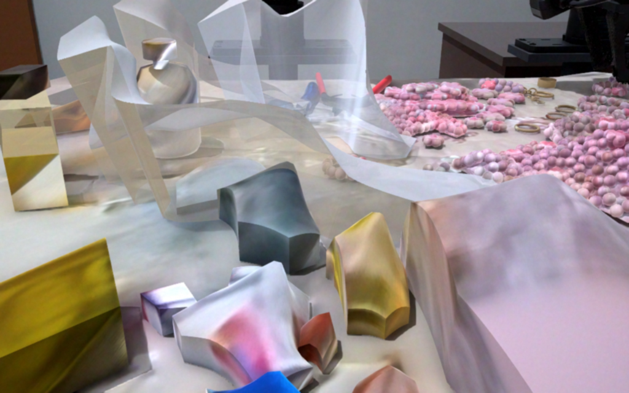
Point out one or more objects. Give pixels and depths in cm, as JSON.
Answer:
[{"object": "white angular block", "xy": [259, 337], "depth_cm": 24.8}, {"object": "small upright block", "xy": [26, 151], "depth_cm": 38.2}, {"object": "dark grey angular block", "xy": [246, 205], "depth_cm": 34.1}, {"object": "yellow wrapper", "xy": [377, 264], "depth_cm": 29.1}, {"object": "reddish-brown wrapped sweet", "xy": [319, 344], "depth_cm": 25.6}]

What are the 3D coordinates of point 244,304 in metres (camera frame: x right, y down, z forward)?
(-0.031, 0.047, 0.264)

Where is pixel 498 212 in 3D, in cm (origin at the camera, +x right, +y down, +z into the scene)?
(8.2, 0.7, 27.0)

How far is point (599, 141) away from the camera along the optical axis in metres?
0.442

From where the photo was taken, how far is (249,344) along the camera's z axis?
9.63 inches

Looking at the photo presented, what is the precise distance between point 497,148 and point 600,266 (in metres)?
0.279

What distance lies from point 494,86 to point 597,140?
0.231 meters

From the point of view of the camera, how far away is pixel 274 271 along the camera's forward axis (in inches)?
10.98

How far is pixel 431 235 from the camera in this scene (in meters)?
0.275

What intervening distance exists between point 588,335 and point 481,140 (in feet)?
1.082

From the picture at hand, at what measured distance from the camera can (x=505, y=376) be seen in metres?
0.211

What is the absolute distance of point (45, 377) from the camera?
0.762ft

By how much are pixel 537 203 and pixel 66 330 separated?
0.205m

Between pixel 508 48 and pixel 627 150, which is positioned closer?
pixel 627 150

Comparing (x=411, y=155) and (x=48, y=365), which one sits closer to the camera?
(x=48, y=365)

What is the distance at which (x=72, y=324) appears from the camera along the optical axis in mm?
234

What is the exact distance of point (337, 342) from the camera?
265mm

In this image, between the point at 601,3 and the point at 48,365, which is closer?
the point at 48,365
